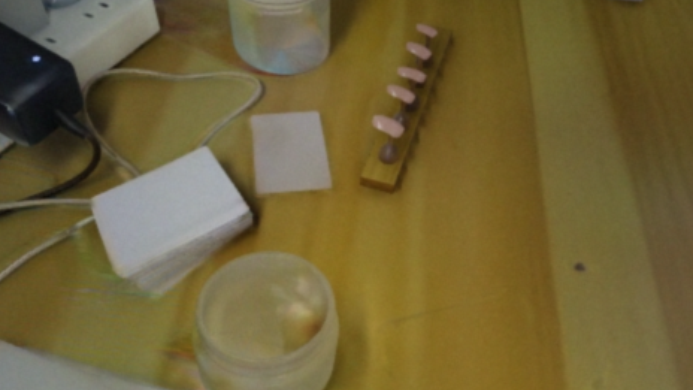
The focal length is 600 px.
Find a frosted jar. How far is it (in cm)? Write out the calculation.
Position in the image: (256, 326)
Edge pixels: (192, 322), (337, 345)
Span in pixels = sqrt((337 - 192)^2 + (345 - 322)^2) = 147 px
Physical span ≈ 5.2 cm
Depth = focal length * physical span / span in pixels = 600 * 5.2 / 147 = 21.2 cm
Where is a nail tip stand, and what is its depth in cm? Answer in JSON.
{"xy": [392, 154], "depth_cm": 30.1}
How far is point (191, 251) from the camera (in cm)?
26.7
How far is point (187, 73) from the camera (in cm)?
35.7
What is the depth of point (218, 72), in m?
0.357
